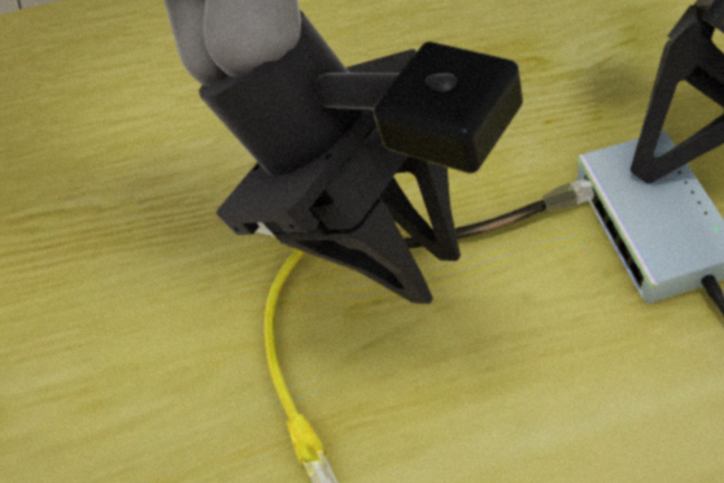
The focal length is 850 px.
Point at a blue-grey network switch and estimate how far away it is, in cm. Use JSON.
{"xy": [676, 227], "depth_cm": 48.8}
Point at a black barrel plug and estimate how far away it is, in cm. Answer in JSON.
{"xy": [711, 287], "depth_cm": 47.7}
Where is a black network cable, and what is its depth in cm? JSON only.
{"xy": [507, 220], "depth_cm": 51.3}
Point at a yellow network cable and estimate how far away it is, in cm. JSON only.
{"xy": [271, 296], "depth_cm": 49.3}
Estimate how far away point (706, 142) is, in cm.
48.2
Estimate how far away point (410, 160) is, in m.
0.39
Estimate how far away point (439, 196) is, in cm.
40.1
